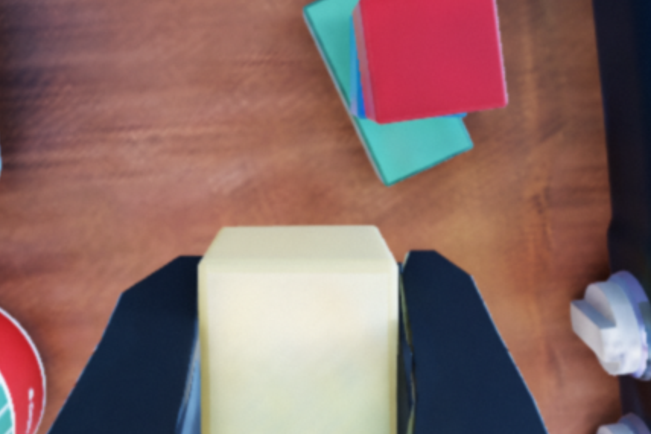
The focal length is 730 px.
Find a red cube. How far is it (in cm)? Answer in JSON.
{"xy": [457, 73], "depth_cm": 16.3}
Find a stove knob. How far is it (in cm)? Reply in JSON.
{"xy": [604, 317], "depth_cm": 23.3}
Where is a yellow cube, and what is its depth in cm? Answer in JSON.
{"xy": [266, 386], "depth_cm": 10.5}
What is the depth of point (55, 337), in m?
0.257
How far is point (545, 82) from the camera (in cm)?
25.1
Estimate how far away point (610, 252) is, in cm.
25.0
